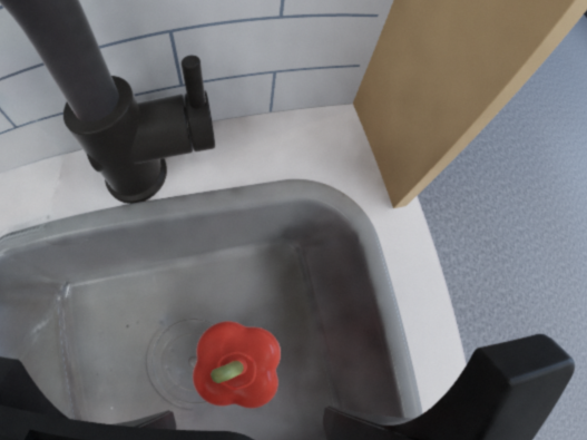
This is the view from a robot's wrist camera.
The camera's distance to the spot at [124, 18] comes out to five inches.
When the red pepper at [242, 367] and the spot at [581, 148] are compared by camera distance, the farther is the spot at [581, 148].
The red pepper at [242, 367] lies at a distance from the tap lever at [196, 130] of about four inches.
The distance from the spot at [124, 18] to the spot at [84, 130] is two inches.
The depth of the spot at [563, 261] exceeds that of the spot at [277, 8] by thirty-two inches.
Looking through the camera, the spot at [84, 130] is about five inches away.
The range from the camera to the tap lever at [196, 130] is six inches.
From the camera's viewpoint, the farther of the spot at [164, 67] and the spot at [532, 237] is the spot at [532, 237].
